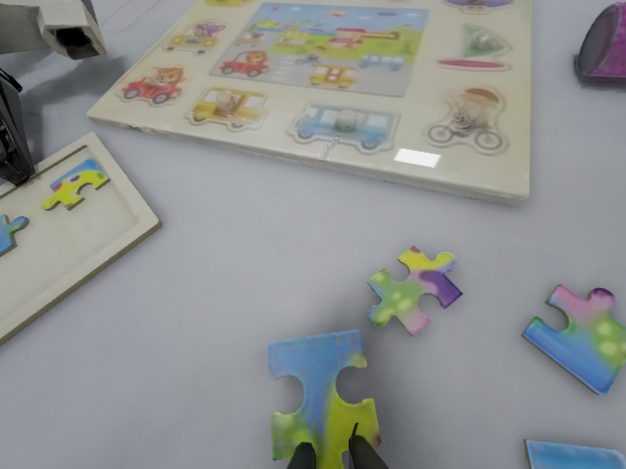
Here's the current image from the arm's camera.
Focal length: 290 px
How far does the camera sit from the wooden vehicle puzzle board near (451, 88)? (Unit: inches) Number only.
6.4

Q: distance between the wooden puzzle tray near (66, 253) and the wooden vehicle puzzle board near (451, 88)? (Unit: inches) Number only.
9.4

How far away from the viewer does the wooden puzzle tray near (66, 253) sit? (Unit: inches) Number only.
6.4

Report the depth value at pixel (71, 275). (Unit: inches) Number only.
6.1

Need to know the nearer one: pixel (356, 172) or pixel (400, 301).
pixel (400, 301)

